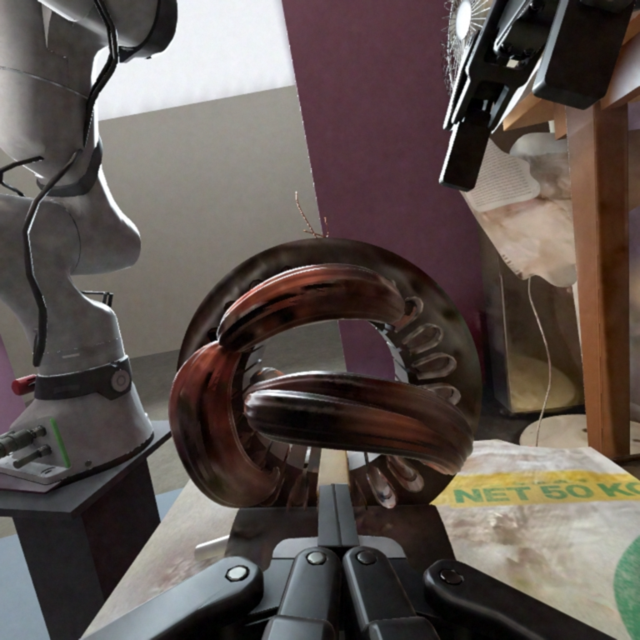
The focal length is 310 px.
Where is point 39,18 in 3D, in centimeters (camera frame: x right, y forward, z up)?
(-32.4, 35.4, 34.8)

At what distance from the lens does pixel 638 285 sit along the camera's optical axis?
3.039ft

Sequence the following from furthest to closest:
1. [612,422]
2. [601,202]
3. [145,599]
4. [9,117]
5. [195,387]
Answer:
[612,422], [601,202], [9,117], [145,599], [195,387]

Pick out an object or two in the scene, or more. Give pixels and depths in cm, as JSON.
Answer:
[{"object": "fan", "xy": [462, 18], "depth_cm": 77.6}, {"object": "motor stator", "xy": [392, 462], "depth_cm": 15.2}]

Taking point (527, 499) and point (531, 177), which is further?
point (531, 177)

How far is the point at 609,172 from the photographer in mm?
429

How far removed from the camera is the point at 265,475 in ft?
0.483

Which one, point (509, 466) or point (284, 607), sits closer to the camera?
point (284, 607)

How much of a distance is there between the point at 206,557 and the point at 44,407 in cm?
34.3

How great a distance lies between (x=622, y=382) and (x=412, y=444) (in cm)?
58.8

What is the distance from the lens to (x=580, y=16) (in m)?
0.103

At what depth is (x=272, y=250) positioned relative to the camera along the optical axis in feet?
0.486

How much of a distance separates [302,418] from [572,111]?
623 millimetres

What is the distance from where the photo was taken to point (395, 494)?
0.475ft

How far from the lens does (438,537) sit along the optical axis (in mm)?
130

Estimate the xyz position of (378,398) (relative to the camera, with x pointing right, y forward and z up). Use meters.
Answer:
(0.019, 0.100, -0.026)

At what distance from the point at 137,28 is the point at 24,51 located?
0.128m

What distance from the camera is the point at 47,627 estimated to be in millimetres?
500
